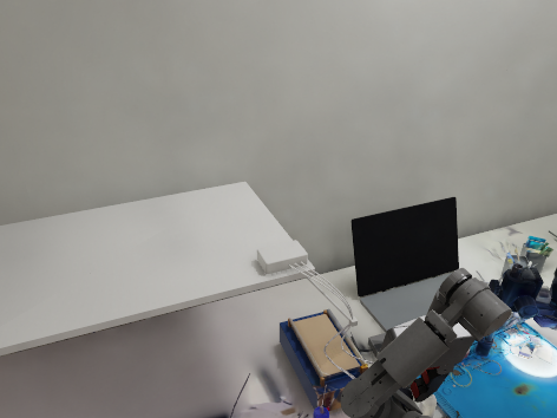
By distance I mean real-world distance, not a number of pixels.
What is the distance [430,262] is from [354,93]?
696mm

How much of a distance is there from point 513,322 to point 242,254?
3.032 ft

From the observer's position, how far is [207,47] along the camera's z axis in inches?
53.39

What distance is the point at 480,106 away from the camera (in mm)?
1849

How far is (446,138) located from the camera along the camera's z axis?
1856mm

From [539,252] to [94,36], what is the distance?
1706mm

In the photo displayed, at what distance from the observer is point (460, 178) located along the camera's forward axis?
1.985 metres

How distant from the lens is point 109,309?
1.051 metres

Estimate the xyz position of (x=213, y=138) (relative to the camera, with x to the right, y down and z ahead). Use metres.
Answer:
(-0.201, -0.215, 1.488)

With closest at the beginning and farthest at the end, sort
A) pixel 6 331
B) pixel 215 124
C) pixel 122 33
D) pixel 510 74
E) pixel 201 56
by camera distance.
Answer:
pixel 6 331 < pixel 122 33 < pixel 201 56 < pixel 215 124 < pixel 510 74

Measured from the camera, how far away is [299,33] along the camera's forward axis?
144.1 centimetres

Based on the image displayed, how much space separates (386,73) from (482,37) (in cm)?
38.8

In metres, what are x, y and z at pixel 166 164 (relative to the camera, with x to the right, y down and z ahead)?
(-0.338, -0.134, 1.469)

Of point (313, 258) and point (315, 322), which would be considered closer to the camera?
point (315, 322)

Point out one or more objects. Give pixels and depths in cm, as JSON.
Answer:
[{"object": "charger", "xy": [293, 250], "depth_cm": 119.0}]

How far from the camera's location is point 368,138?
1715mm

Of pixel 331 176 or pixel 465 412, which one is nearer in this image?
pixel 465 412

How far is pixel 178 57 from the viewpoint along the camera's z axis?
133.8 centimetres
